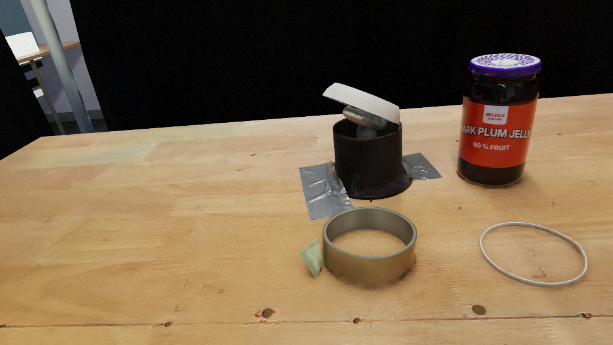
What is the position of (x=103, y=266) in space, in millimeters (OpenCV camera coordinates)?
(-197, 91, 367)

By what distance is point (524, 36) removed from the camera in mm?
823

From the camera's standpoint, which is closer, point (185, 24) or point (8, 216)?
point (8, 216)

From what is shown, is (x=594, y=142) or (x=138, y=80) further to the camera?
(x=138, y=80)

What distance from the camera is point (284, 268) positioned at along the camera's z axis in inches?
13.37

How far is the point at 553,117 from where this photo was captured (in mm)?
570

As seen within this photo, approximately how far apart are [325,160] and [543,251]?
276 mm

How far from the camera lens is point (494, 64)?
1.256 ft

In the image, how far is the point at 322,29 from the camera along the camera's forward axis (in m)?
0.820

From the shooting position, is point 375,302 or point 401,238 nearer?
point 375,302

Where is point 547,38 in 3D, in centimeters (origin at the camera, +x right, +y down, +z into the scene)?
(53.1, -29.5, 83.4)

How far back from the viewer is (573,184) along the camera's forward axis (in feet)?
1.341

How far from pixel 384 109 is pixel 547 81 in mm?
718

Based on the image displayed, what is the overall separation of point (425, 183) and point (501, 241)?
0.385 ft

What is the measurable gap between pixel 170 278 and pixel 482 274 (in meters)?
0.270

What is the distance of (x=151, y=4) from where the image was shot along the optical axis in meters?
0.845

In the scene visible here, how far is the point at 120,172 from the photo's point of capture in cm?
55.5
